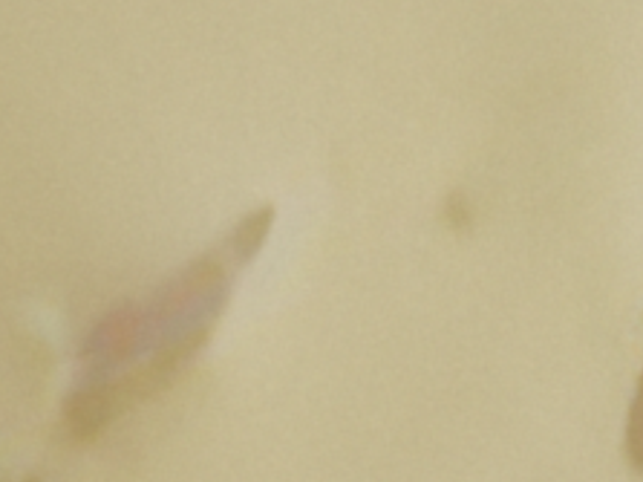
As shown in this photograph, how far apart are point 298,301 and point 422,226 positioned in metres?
0.021

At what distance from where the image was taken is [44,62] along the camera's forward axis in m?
0.159

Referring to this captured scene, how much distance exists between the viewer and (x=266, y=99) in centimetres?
15.8

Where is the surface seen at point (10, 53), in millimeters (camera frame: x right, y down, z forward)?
(-42, -25, 159)

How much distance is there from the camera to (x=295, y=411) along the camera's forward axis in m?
0.159

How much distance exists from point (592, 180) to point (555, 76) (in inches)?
0.62

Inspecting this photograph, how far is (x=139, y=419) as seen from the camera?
0.159 meters

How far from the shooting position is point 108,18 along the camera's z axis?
0.520 ft

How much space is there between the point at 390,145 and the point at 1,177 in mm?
54

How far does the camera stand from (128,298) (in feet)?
0.522

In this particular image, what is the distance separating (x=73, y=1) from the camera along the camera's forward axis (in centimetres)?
15.9

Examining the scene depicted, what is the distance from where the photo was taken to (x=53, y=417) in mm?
160

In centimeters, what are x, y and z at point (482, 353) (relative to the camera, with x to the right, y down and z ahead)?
(2.4, 1.6, 15.7)

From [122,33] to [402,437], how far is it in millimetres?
69

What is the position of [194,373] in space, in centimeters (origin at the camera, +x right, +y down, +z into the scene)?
(-1.8, 1.9, 15.9)

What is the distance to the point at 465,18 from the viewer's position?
15.7cm
